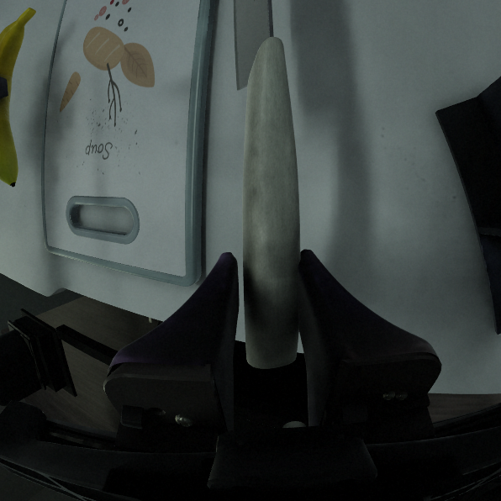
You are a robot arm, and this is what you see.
Question: To get my fingers lined up with the yellow banana located at (x=4, y=47), which way and how far do I move sideways? [millimetres]
Answer: Roughly 279 mm to the left.

Question: How far is the white cutting board located at (x=130, y=29) beyond where the jaws currently end, along the gripper axis? [millimetres]
Answer: Roughly 178 mm.

Question: The white cutting board located at (x=130, y=29): how far above or below the gripper axis, as the wrist camera sees it? [millimetres]
Answer: About 132 mm up.

Question: how much further forward from the gripper tips to the yellow banana located at (x=4, y=47)
[millimetres]
Answer: That'd be 170 mm.

Question: So is the white cutting board located at (x=130, y=29) left of the fingers, or right of them?
Answer: Easy: left.

